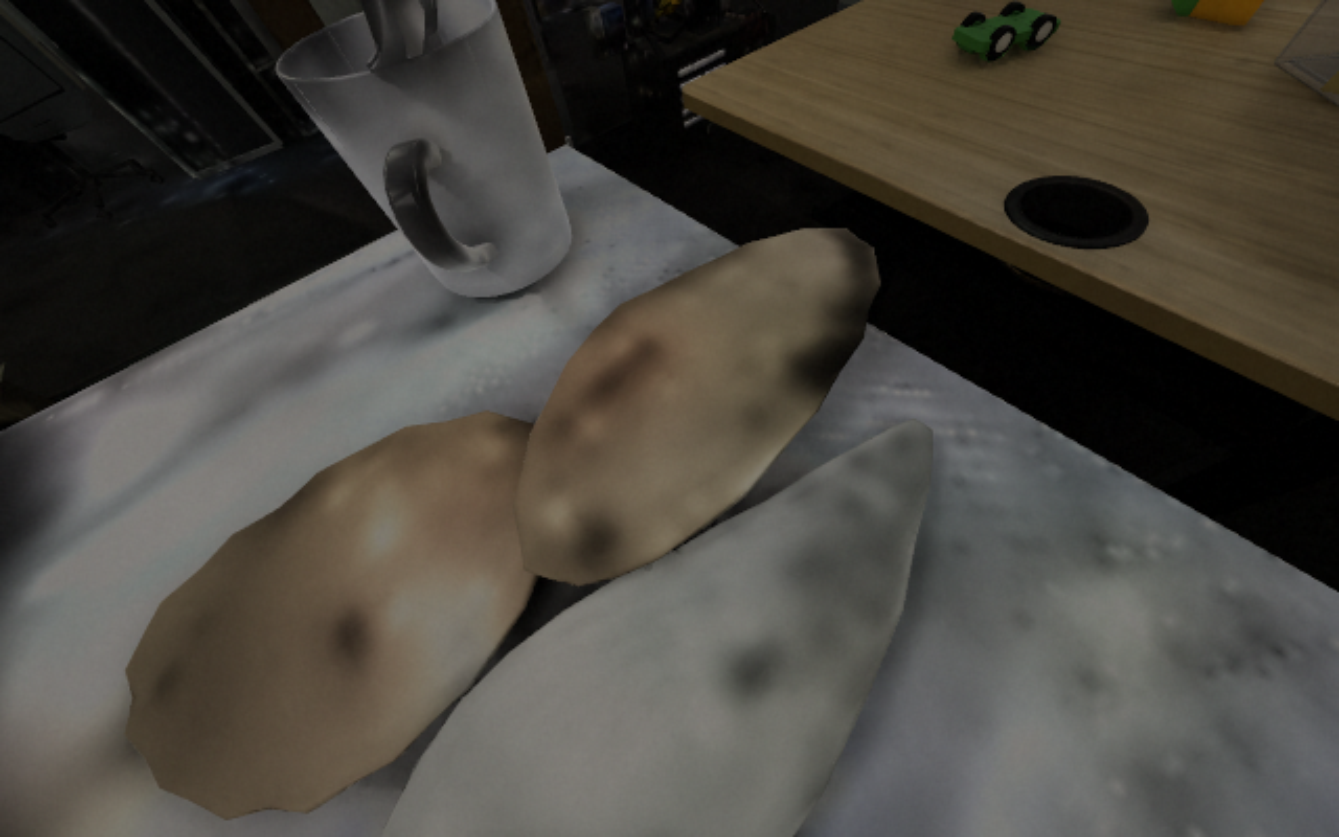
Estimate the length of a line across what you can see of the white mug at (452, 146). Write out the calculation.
Actual size ~ 6.5 cm
Endpoints: (358, 178), (535, 119)
Size in the image = sqrt((535 - 358)**2 + (178 - 119)**2) = 187 px
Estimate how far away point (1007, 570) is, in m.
0.110
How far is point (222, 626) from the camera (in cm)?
11.4
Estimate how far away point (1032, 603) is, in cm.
10.6
